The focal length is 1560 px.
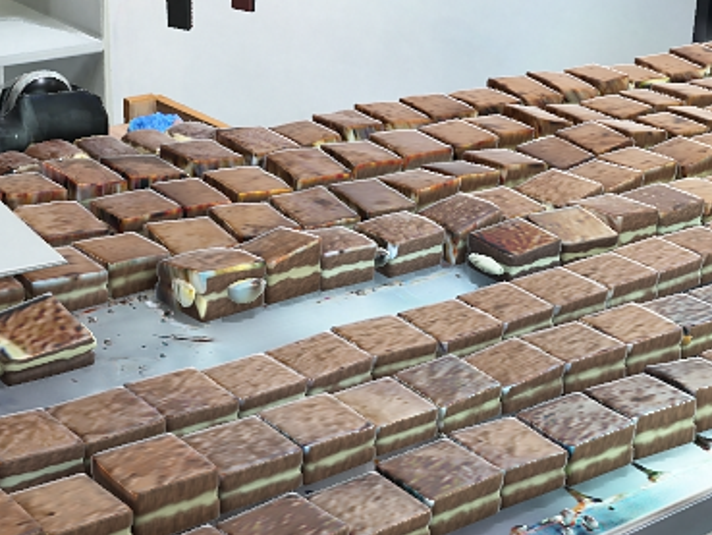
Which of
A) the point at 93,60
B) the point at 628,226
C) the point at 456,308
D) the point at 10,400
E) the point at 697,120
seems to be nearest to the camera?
the point at 10,400

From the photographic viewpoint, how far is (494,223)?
131.7 cm

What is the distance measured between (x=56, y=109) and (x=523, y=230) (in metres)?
0.727

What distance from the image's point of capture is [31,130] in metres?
1.795

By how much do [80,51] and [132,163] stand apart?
1060 millimetres

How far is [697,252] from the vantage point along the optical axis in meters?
1.283

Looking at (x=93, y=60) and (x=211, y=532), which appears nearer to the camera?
(x=211, y=532)

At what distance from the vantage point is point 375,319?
3.771 feet

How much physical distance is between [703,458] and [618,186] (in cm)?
43.6

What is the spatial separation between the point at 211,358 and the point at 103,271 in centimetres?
12.7

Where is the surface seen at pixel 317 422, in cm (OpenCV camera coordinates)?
(-2.4, 9.8, 99.4)

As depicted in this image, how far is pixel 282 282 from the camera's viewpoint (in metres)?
1.219

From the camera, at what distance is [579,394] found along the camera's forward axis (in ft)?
3.411

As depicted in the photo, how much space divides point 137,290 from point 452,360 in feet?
0.912

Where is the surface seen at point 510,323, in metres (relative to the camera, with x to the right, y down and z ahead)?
(0.115, 0.042, 1.154)

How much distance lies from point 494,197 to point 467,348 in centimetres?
26.2

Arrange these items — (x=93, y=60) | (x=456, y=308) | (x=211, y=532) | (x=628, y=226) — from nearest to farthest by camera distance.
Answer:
(x=211, y=532) < (x=456, y=308) < (x=628, y=226) < (x=93, y=60)

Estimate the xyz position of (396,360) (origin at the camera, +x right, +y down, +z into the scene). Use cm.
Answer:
(2.9, 6.5, 110.3)

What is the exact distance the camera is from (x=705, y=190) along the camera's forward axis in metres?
1.410

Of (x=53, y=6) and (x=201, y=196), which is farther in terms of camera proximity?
(x=53, y=6)

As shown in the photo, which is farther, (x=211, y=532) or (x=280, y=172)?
(x=280, y=172)

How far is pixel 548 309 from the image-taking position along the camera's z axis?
117.7 centimetres

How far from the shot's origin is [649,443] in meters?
1.017
